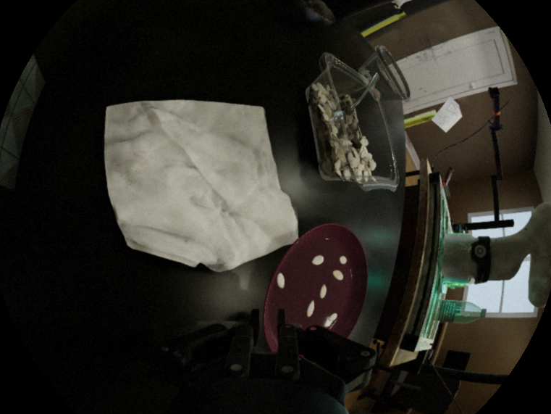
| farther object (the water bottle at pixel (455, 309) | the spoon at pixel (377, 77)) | the water bottle |
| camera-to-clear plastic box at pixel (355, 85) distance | 25 centimetres |
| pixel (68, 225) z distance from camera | 9 centimetres |
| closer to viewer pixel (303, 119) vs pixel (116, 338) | pixel (116, 338) |
